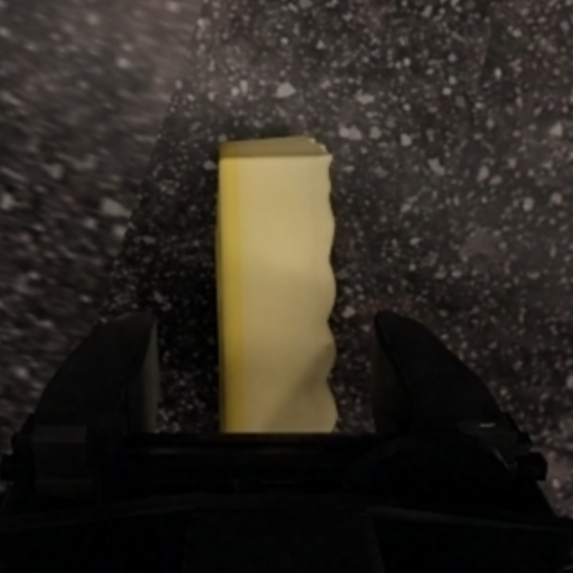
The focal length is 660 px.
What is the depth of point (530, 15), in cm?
20.7
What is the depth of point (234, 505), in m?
0.101
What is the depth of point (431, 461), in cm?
10.8
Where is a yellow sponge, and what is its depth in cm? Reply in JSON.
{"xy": [253, 338], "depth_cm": 17.1}
